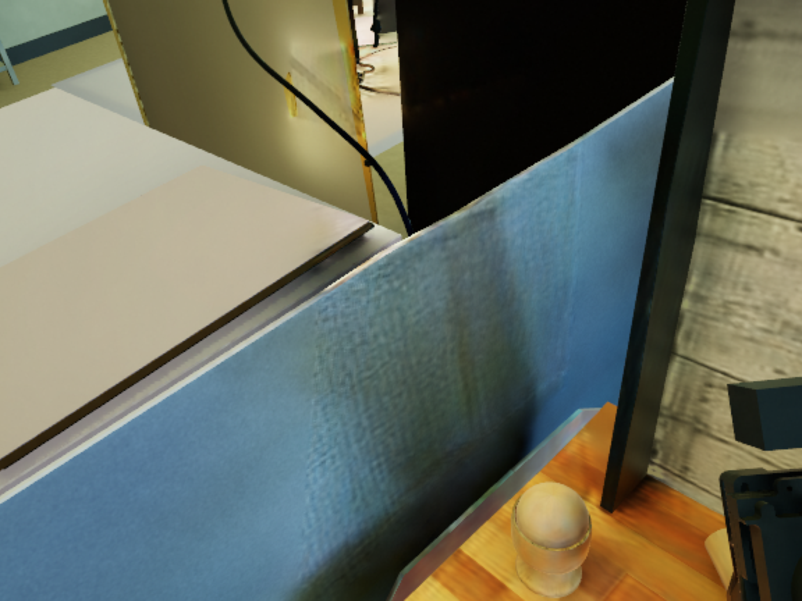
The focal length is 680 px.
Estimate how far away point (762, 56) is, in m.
0.303
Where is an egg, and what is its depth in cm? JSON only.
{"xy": [554, 522], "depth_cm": 39.8}
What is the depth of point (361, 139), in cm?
124.7
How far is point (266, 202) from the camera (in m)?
0.552
